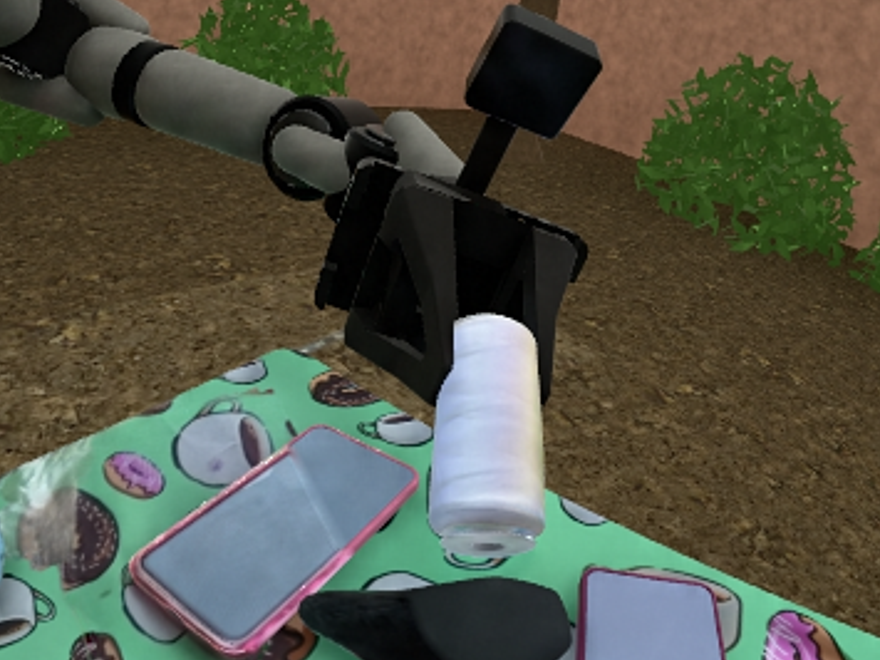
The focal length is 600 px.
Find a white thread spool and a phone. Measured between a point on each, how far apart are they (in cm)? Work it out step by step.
White thread spool: pixel (479, 413), depth ≈ 14.7 cm
Phone: pixel (224, 574), depth ≈ 25.7 cm
Gap across the image ≈ 16.6 cm
Depth gap = 25.7 − 14.7 = 11.0 cm
Straight-line distance = √(gap across the image² + depth gap²) = √(16.6² + 11.0²) = 19.9 cm
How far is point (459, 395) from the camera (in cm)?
15.3
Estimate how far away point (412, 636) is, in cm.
22.8
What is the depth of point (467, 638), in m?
0.23
